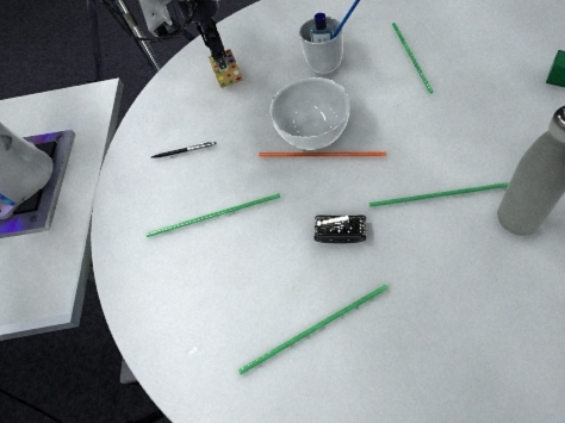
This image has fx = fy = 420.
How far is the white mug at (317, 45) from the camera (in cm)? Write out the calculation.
Real size ≈ 8.9 cm
Edges: (301, 45), (343, 45)
Size in pixels = 343 - 301 = 42 px
Distance from the camera = focal length * real size / size in pixels = 420 * 8.9 / 42 = 89.0 cm
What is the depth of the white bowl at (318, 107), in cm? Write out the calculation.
Real size ≈ 14.9 cm
Edges: (270, 113), (348, 113)
Size in pixels = 348 - 270 = 78 px
Distance from the camera = focal length * real size / size in pixels = 420 * 14.9 / 78 = 80.2 cm
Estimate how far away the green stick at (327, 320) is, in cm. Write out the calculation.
Real size ≈ 24.9 cm
Edges: (239, 372), (387, 286)
Size in pixels = sqrt((387 - 239)^2 + (372 - 286)^2) = 171 px
Distance from the camera = focal length * real size / size in pixels = 420 * 24.9 / 171 = 61.2 cm
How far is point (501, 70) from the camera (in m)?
0.893
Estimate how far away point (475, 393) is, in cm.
55.9
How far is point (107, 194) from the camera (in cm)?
82.4
